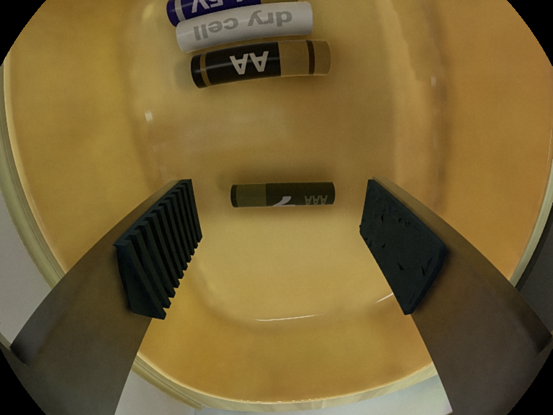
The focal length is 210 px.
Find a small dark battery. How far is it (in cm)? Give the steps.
Position in the image: (250, 194)
Opposite edges: (229, 195), (335, 192)
Apparent span = sqrt((335 - 229)**2 + (195 - 192)**2) = 106 px
Real span ~ 4.4 cm
Depth = focal length * real span / apparent span = 210 * 4.4 / 106 = 8.7 cm
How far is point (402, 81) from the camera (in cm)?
7.2
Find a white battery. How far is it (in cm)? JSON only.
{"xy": [284, 17], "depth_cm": 5.3}
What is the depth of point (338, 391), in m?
0.089
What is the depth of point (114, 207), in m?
0.067
